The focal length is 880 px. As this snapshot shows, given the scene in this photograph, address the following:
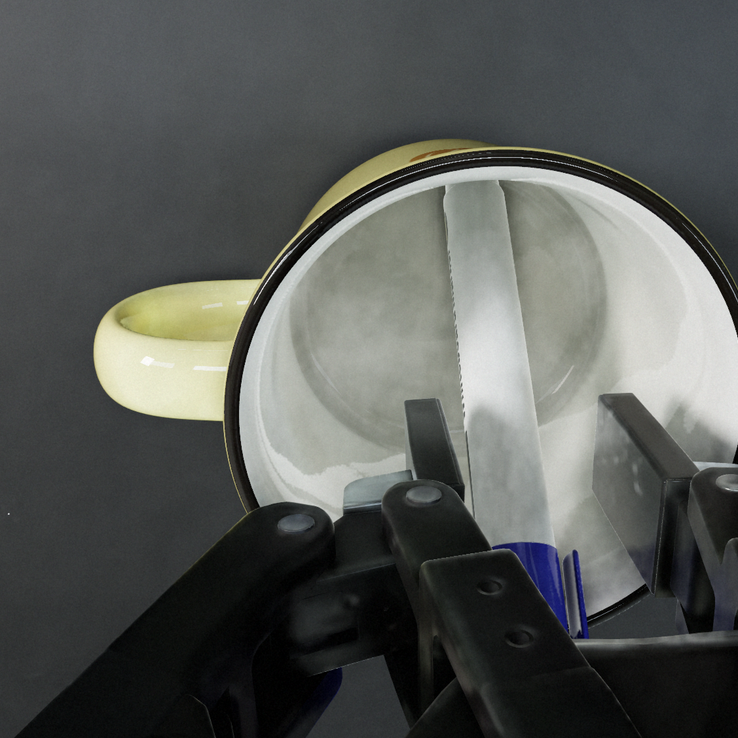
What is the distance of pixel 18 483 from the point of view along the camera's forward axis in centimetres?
25.5

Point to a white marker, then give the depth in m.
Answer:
(502, 348), 0.184 m

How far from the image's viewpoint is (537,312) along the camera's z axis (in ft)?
0.760

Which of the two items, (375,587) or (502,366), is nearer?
(375,587)

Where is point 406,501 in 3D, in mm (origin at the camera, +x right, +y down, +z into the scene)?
(5, 19, 126)

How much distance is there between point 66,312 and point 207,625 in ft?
0.517

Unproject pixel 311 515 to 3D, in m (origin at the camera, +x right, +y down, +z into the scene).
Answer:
(-0.008, 0.020, 0.123)

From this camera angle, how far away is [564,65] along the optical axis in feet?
0.724

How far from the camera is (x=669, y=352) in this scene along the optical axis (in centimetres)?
18.3

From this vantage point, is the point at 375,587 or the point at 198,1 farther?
the point at 198,1

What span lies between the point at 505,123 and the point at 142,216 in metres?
0.097

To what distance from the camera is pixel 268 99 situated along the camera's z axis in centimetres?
22.1

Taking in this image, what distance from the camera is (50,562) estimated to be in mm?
264

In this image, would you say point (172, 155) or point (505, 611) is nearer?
point (505, 611)

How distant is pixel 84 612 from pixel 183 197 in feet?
0.433

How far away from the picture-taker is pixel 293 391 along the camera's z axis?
0.209m

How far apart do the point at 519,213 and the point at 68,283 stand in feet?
0.395

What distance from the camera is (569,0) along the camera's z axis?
216mm
